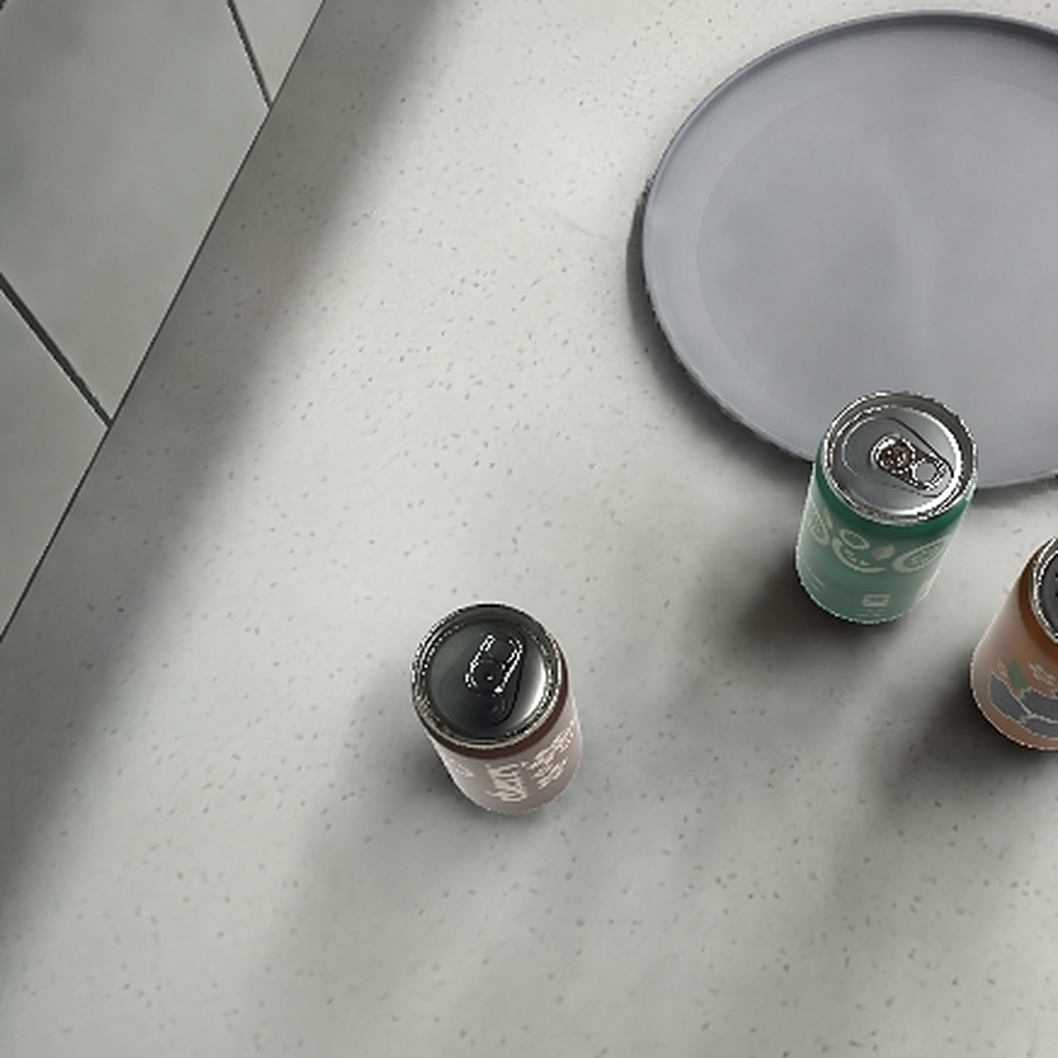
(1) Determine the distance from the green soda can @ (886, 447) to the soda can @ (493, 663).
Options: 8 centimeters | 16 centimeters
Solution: 16 centimeters
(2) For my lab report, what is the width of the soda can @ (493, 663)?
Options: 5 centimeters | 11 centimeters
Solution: 5 centimeters
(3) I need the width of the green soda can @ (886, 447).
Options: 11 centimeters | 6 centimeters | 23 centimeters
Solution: 6 centimeters
